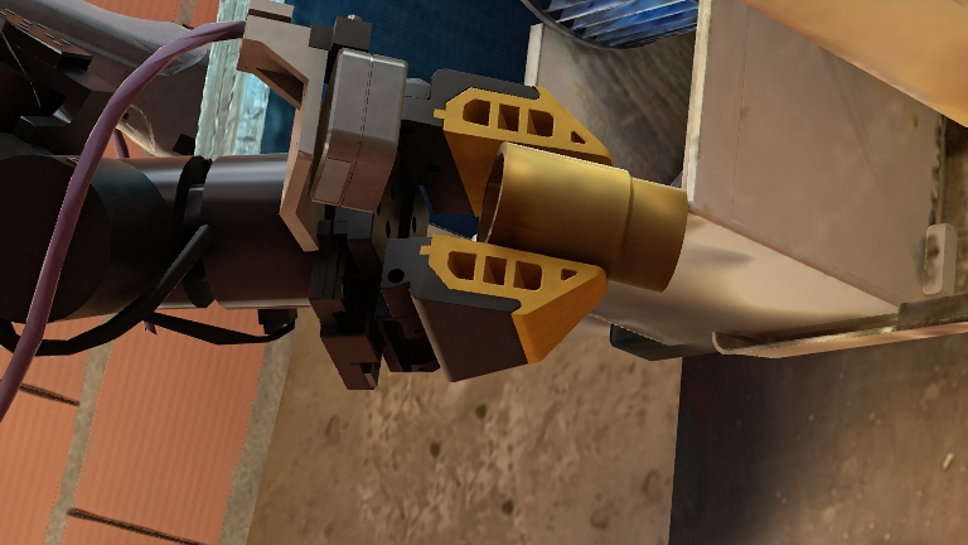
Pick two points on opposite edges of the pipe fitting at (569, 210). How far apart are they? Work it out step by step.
Real size ≈ 7.6 cm
Opposite edges: (486, 186), (681, 244)
Apparent size = √((681 − 486)² + (244 − 186)²) = 203 px
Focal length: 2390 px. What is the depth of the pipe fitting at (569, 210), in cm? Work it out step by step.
Distance from the camera = focal length × real size / apparent size = 2390 × 7.6 / 203 = 89.5 cm
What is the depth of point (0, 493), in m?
2.30
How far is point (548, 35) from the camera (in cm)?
106.4
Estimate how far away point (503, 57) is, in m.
1.14
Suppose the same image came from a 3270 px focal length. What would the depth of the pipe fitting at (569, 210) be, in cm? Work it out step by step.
Distance from the camera = focal length × real size / apparent size = 3270 × 7.6 / 203 = 122.4 cm
